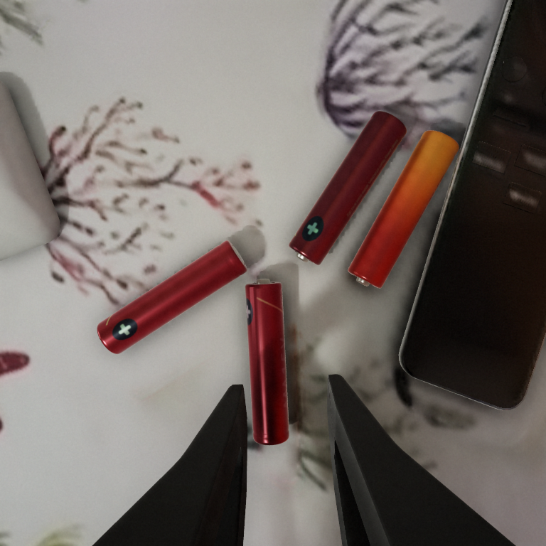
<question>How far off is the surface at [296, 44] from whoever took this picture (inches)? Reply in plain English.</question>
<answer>I'd say 5.1 inches.</answer>
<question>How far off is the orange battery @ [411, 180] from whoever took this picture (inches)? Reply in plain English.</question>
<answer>I'd say 4.8 inches.</answer>
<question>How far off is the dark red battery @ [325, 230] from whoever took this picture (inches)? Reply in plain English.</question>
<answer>I'd say 4.8 inches.</answer>
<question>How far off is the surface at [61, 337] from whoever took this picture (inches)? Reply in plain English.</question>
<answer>I'd say 5.3 inches.</answer>
